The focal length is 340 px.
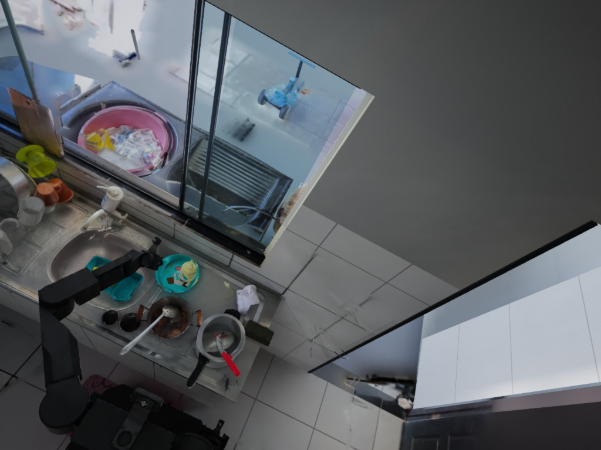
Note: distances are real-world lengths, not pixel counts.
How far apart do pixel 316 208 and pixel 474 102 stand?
56.6 centimetres

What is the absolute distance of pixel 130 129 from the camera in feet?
7.041

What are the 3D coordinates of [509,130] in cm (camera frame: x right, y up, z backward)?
(45.5, 20.6, -73.3)

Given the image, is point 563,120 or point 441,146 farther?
point 441,146

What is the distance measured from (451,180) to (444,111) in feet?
0.649

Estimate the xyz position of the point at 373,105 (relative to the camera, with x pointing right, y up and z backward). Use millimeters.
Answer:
(174, 285, -800)

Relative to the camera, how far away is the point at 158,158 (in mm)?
1977

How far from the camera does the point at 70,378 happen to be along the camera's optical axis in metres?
1.013

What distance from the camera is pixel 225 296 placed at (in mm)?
1629

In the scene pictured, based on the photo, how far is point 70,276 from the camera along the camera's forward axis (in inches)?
46.84

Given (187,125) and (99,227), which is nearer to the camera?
(187,125)

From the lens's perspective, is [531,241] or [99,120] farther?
[99,120]

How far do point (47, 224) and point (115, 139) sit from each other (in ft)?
2.488

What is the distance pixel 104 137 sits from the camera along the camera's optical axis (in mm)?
2072

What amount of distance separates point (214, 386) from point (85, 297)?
61.9 centimetres

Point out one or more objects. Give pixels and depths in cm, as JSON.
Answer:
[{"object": "sliding window", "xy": [91, 167], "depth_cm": 154.8}, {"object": "wooden cutting board", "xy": [40, 123], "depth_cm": 140.4}, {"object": "larger dark round cup", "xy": [127, 325], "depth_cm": 142.3}, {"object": "metal skimmer", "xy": [169, 311], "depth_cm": 147.9}, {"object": "window sash", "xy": [236, 89], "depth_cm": 97.0}, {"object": "pink laundry basin", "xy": [114, 116], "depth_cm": 208.9}]

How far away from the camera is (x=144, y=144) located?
6.893 ft

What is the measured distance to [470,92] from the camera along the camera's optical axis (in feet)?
2.312
